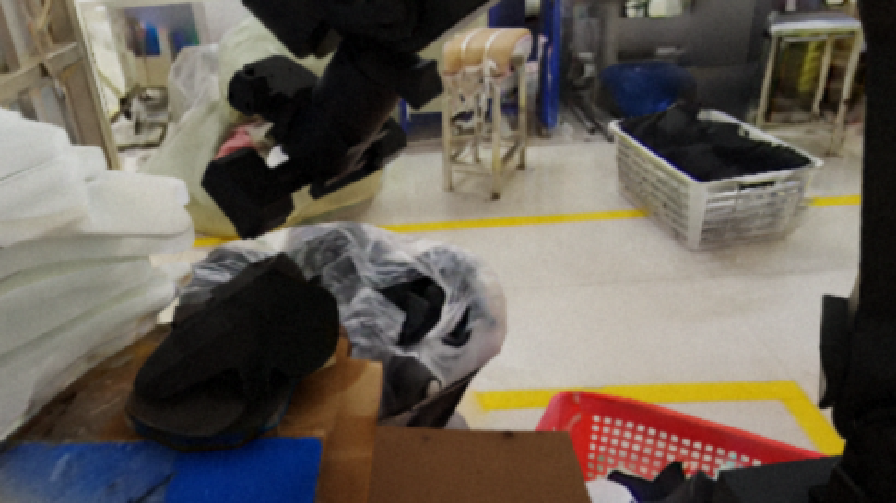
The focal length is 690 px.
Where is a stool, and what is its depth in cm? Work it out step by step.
Location: (469, 50)
Opposite edges: (483, 172), (487, 27)
Size in pixels = sqrt((487 - 483)^2 + (172 - 27)^2) = 145 px
Real size ≈ 50.8 cm
Depth = focal length * real size / size in pixels = 690 * 50.8 / 145 = 241.7 cm
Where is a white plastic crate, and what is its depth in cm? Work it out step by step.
Location: (677, 164)
Opposite edges: (614, 136), (790, 220)
Size in pixels = sqrt((790 - 614)^2 + (220 - 136)^2) = 195 px
Real size ≈ 58.5 cm
Depth = focal length * real size / size in pixels = 690 * 58.5 / 195 = 207.0 cm
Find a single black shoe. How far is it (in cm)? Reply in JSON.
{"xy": [284, 323], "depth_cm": 61.9}
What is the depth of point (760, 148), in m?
2.045
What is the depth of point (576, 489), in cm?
61.2
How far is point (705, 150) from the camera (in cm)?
210.2
